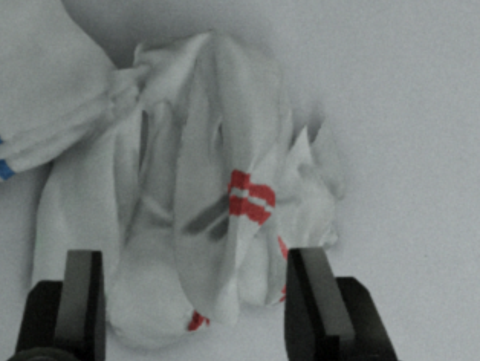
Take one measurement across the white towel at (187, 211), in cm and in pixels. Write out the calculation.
Actual span: about 21.3 cm
Edge pixels: (111, 327), (284, 66)
Span in pixels = sqrt((284 - 111)^2 + (327 - 66)^2) = 313 px
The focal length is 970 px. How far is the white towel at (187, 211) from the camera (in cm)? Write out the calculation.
Depth = focal length * actual span / span in pixels = 970 * 21.3 / 313 = 66.0 cm
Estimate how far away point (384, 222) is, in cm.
72.4
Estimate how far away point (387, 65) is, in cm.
73.1
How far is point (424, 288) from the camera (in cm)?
72.4
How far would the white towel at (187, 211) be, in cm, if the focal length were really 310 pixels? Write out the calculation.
Depth = focal length * actual span / span in pixels = 310 * 21.3 / 313 = 21.1 cm
